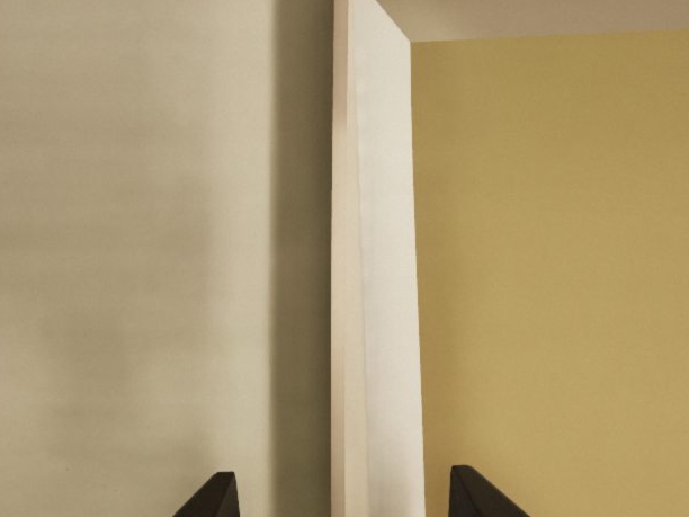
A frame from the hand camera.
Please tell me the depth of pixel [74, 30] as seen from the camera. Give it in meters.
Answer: 0.143 m
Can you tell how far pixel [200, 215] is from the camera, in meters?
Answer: 0.142 m
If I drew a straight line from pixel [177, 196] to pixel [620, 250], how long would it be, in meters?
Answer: 0.087 m
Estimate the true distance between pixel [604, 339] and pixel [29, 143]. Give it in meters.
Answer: 0.119 m
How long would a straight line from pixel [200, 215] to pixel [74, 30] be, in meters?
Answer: 0.045 m
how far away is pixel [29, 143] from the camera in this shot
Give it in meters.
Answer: 0.142 m
